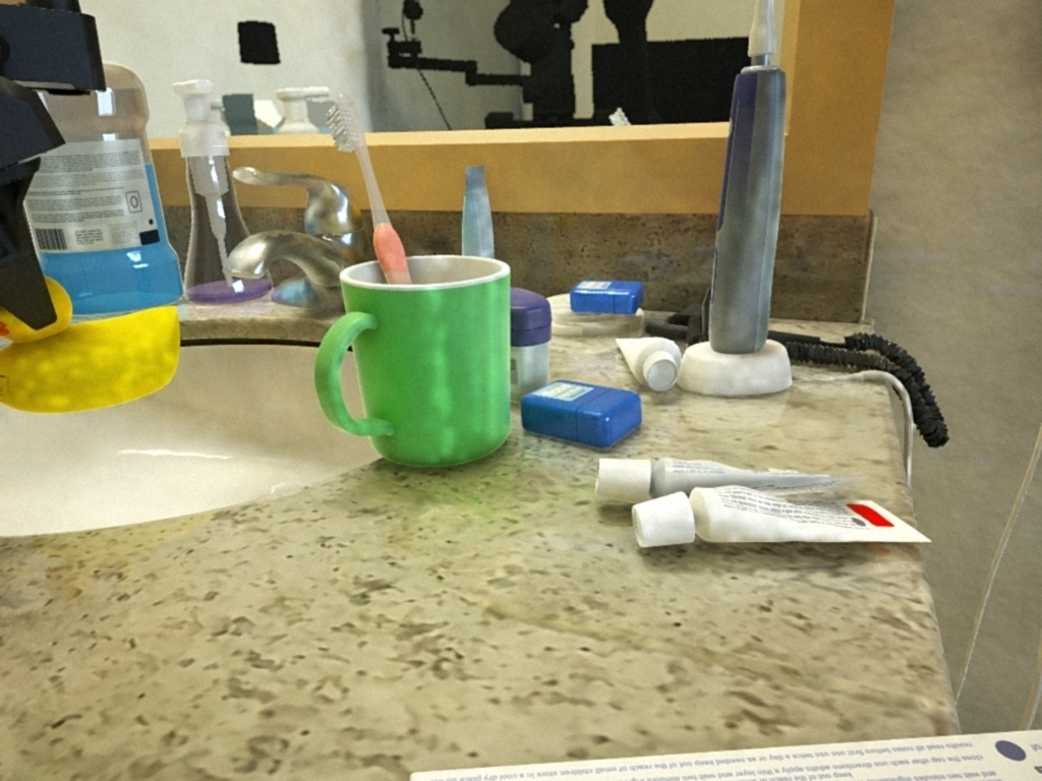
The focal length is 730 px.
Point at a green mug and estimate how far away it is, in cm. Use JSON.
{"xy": [459, 402], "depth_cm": 32.1}
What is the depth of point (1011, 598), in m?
0.593
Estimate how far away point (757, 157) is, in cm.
37.6
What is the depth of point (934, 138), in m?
0.511
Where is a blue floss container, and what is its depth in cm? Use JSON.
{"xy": [579, 409], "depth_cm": 35.1}
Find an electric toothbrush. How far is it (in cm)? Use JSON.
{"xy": [731, 329], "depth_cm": 40.7}
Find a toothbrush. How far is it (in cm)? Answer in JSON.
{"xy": [394, 265], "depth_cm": 34.9}
